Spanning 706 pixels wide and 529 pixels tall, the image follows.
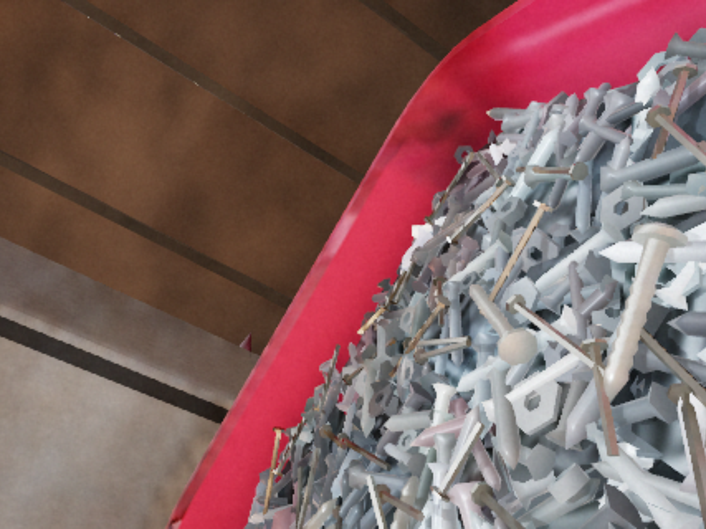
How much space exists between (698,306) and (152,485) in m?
0.467

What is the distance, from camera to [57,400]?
0.397 meters

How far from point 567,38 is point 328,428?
0.378ft

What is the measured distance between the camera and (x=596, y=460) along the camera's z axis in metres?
0.073

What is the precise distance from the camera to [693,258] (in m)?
0.071

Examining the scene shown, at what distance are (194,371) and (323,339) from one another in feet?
1.056

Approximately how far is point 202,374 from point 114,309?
115 mm

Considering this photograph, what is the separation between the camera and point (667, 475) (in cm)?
6.7

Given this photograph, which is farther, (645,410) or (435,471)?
(435,471)

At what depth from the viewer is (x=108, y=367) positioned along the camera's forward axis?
1.315 feet

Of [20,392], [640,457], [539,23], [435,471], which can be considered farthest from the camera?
[20,392]

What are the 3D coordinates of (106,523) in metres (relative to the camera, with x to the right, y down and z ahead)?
(-0.217, 0.228, 0.428)

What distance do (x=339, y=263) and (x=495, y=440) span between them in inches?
3.56

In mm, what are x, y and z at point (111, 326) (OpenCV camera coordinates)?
(-220, 57, 444)

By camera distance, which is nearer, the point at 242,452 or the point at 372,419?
the point at 372,419

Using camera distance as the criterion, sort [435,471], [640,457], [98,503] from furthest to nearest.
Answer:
[98,503] → [435,471] → [640,457]

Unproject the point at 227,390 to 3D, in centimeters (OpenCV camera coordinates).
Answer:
(-11.6, 11.7, 45.1)

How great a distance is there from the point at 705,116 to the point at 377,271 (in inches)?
4.00

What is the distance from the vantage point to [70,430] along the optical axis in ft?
1.327

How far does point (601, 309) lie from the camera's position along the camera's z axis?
82 millimetres

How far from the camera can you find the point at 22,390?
389 mm

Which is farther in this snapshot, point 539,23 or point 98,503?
point 98,503

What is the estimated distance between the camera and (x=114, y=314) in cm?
47.1
